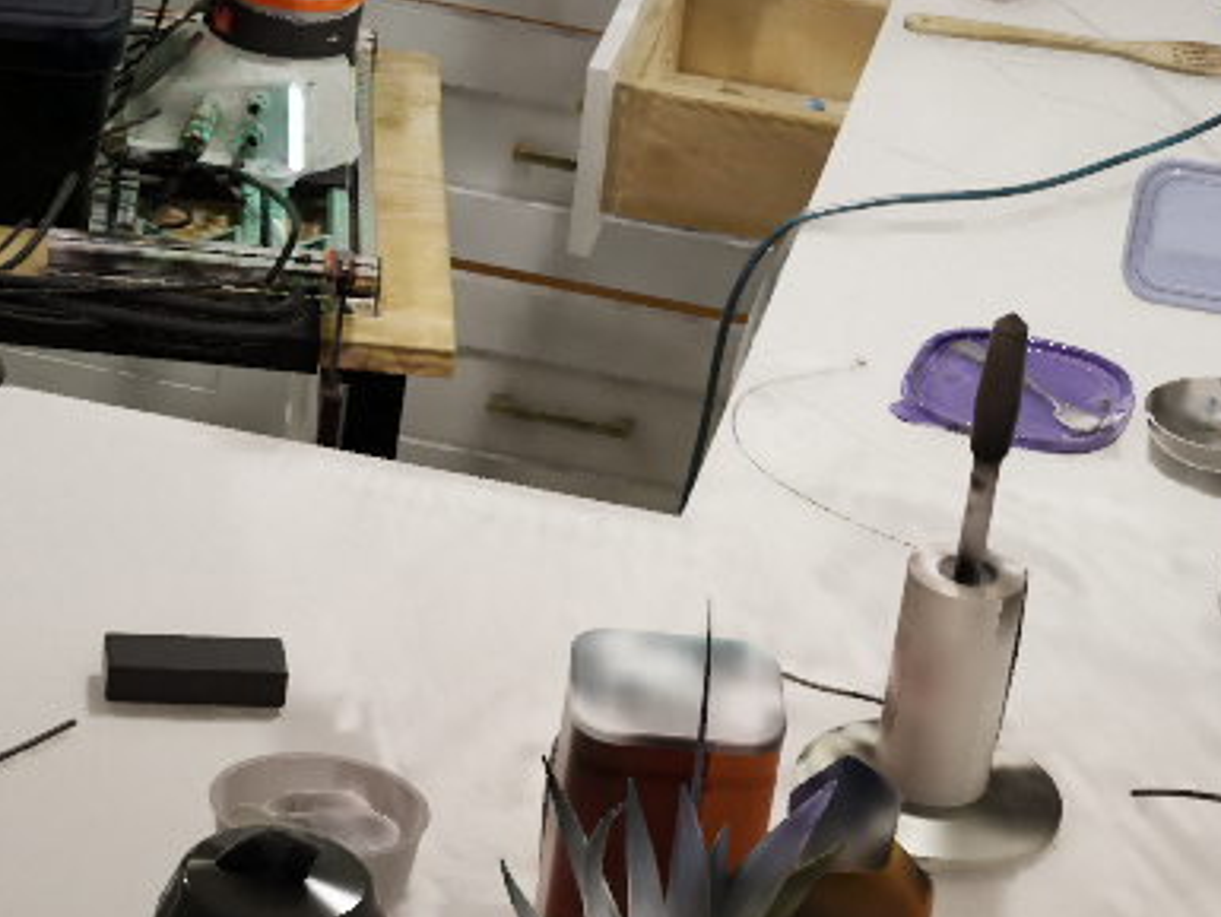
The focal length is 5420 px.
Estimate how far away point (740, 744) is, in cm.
321.8
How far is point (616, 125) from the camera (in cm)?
476.7
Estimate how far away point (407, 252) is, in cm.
464.1
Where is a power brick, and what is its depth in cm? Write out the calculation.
Pixel: (188, 680)
Opposite edges: (101, 667), (288, 673)
Size in pixels = √((288 - 101)² + (673 - 667)²) = 187 px
Physical size ≈ 12.3 cm
Depth = focal length × physical size / size in pixels = 5420 × 12.3 / 187 = 356.5 cm
